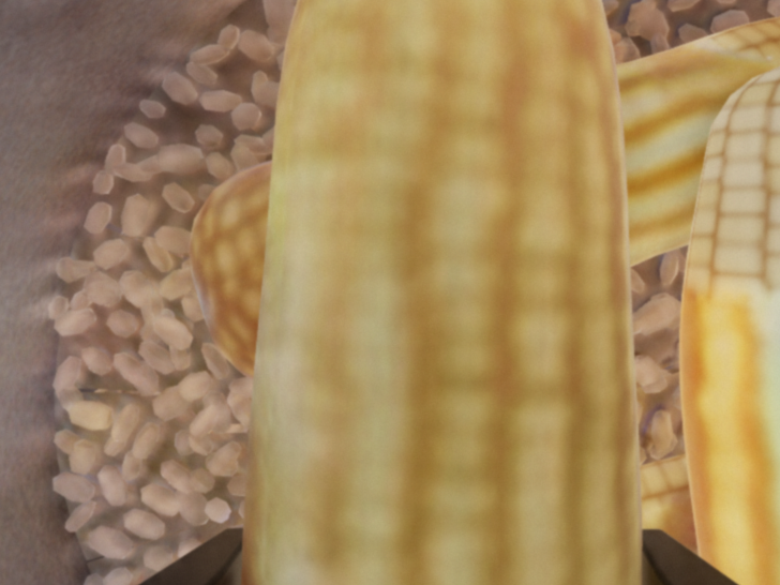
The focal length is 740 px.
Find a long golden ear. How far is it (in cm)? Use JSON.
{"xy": [370, 432], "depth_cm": 7.6}
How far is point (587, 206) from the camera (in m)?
0.081
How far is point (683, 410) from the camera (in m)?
0.131
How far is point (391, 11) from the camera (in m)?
0.077
